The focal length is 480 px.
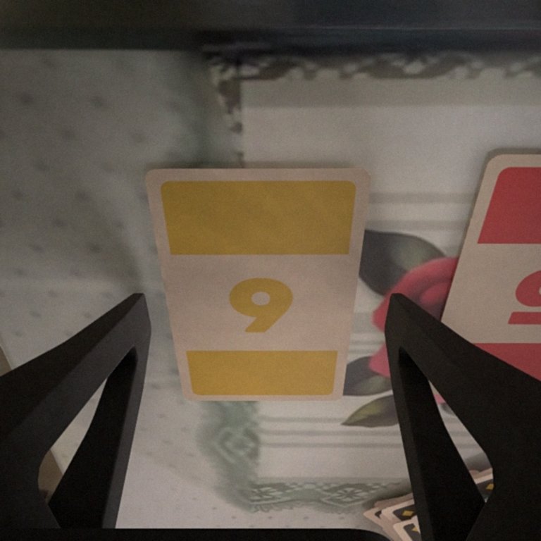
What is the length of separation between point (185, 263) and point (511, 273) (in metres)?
0.09

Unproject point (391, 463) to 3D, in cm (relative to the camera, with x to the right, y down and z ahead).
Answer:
(4.8, 7.6, 18.9)

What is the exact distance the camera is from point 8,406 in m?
0.07

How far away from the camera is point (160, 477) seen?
0.20 m

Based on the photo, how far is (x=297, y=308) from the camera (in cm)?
13.8

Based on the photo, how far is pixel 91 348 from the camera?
0.09 meters

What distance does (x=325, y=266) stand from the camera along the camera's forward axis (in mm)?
129

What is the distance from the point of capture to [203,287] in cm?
13.4

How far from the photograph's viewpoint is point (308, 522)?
0.22m

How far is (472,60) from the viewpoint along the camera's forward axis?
0.326 feet

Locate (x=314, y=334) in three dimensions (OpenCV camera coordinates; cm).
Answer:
(1.3, 2.0, 14.5)

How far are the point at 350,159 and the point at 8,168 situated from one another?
0.267 feet

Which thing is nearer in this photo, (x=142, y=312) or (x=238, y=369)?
(x=142, y=312)

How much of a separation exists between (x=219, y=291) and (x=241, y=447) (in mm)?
78

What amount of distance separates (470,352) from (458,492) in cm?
3.6

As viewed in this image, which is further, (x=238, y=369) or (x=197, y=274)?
(x=238, y=369)

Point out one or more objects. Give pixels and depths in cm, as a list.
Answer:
- card [226, 234]: 12.3 cm

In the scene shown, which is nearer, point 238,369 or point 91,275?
point 91,275
